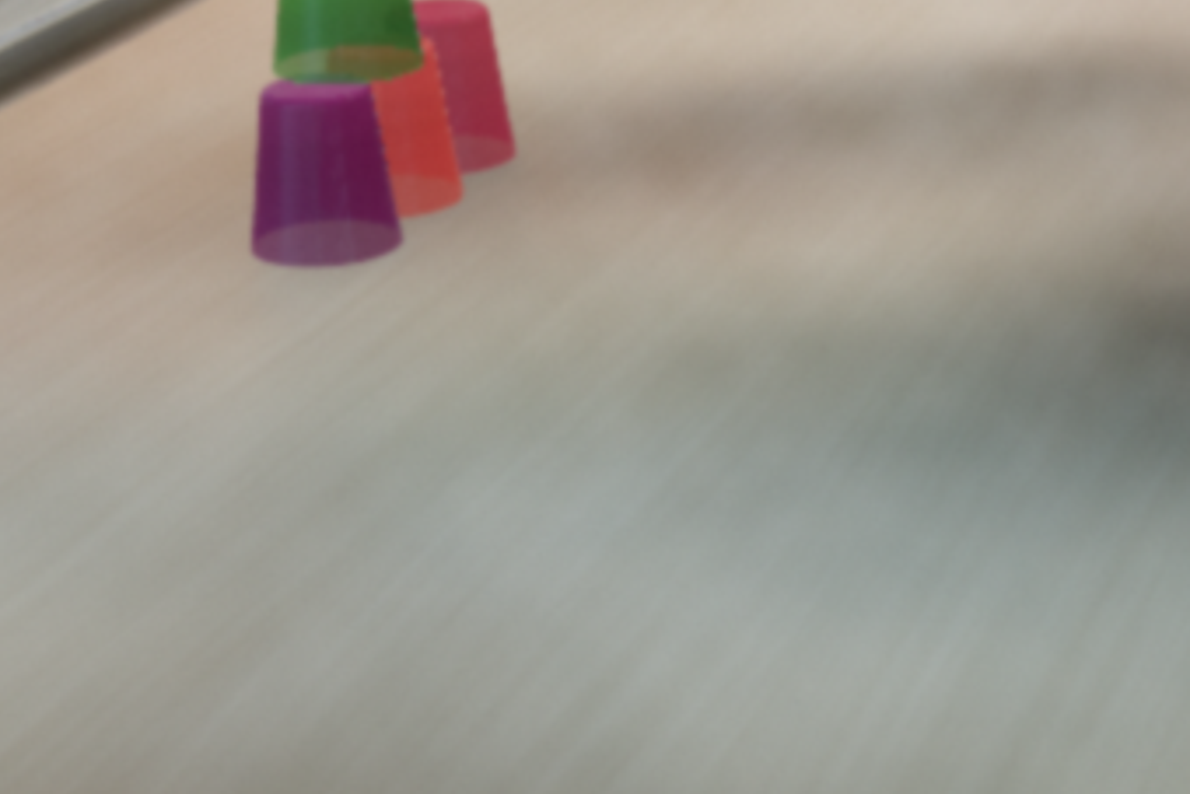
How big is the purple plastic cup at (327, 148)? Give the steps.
Physical span ~ 9.0 cm
Edges: (327, 84), (327, 265)
Span in the image = 265 - 84 = 181 px
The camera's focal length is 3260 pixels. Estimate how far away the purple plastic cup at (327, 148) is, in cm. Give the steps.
Depth = focal length * physical span / span in the image = 3260 * 9.0 / 181 = 162.1 cm
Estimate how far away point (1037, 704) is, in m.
1.112
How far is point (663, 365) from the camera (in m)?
1.453
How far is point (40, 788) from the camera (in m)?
1.110
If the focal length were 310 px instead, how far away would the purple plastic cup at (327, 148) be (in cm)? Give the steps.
Depth = focal length * physical span / span in the image = 310 * 9.0 / 181 = 15.4 cm
